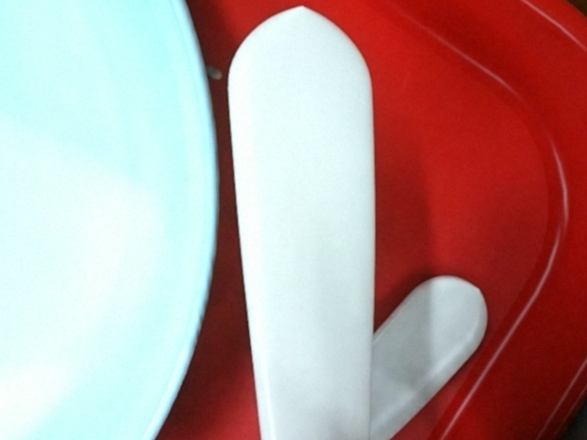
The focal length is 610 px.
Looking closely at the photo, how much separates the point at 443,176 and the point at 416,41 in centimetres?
3.0

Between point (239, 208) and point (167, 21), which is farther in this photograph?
point (167, 21)

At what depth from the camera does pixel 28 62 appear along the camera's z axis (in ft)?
0.388

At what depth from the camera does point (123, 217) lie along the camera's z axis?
124mm

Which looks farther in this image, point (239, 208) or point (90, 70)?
point (90, 70)

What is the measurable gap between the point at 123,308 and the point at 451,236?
7.3 cm

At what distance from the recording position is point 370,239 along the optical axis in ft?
0.285

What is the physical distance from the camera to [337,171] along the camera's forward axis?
0.278 feet

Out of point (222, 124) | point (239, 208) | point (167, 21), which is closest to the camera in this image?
point (239, 208)

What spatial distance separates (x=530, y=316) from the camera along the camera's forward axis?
140mm

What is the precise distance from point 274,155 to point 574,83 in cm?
7.6

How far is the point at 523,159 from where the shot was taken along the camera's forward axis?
0.450ft

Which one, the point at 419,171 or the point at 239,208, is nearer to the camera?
the point at 239,208

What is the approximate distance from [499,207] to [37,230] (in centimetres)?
9.9

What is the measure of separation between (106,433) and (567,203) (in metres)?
0.110

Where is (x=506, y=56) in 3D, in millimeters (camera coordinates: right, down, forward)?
(44, -34, 129)

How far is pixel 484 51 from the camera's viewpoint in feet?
0.427

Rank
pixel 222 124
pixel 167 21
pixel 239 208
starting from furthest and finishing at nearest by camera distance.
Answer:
pixel 222 124 → pixel 167 21 → pixel 239 208

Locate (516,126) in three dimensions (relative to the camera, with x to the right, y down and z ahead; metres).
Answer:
(0.049, -0.021, 0.136)

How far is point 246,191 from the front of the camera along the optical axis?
0.083 meters

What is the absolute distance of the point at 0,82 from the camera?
118 mm

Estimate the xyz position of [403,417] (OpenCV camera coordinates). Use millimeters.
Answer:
(24, 43, 134)

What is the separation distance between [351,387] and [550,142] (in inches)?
3.21
